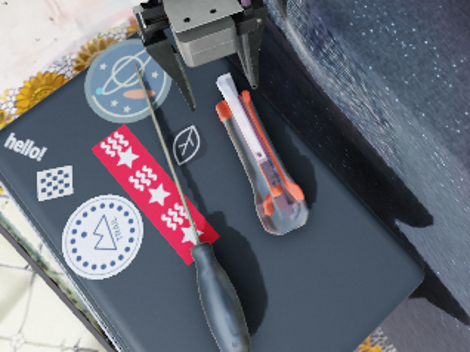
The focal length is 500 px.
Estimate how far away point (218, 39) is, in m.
0.354
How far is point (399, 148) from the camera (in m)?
0.493
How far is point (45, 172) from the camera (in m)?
0.481
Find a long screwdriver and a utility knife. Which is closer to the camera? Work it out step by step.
Long screwdriver: pixel (228, 303), depth ≈ 42.3 cm
Utility knife: pixel (259, 156), depth ≈ 47.4 cm
Compare the depths: 42.3 < 47.4
Closer to the camera: long screwdriver
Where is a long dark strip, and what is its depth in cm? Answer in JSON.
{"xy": [9, 237], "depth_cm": 51.6}
